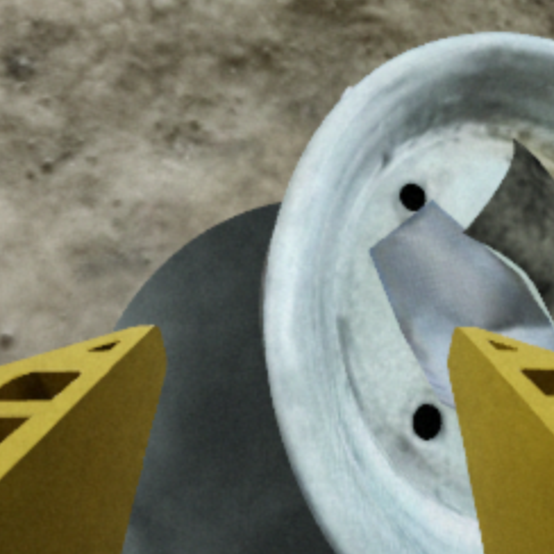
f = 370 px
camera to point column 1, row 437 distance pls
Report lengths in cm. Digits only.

6.9

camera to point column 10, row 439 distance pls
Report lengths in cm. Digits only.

6.0

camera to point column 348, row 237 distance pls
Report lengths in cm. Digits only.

13.5

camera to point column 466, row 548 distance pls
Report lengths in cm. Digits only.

12.3

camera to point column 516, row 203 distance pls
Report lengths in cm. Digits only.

12.7

